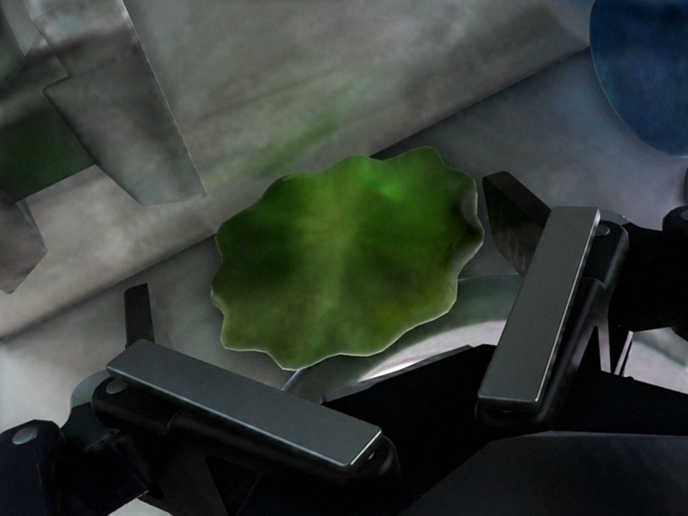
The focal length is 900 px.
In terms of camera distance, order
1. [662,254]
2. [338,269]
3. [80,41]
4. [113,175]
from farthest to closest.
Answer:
1. [338,269]
2. [662,254]
3. [113,175]
4. [80,41]

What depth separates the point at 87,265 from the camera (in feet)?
0.753

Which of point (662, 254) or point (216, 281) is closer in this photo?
point (662, 254)

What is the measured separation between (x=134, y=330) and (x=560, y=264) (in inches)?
3.56

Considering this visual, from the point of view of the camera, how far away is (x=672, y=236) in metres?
0.177

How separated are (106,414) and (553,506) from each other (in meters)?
0.099

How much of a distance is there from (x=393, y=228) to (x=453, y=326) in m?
0.041

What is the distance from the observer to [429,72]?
0.750 feet

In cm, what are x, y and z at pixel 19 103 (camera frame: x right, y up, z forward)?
(-4.4, 2.1, 12.2)

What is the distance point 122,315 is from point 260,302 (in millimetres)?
51

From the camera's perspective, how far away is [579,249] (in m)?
0.167

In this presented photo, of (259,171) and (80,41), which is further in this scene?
(259,171)

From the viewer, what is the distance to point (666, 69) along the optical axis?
0.212 meters

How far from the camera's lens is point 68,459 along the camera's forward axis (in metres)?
0.165

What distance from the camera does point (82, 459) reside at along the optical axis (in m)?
0.166

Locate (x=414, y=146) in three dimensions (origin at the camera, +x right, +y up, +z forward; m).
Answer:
(0.021, 0.032, 0.261)

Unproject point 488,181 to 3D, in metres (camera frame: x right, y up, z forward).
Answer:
(0.035, 0.019, 0.218)

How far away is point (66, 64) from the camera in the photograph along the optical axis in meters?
0.118

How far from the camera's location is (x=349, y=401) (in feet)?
0.527

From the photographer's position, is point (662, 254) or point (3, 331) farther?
point (3, 331)

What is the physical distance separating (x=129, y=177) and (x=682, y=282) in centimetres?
11.0

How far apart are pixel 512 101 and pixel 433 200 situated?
0.060 metres

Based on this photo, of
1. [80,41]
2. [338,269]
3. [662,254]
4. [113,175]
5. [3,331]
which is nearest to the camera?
[80,41]
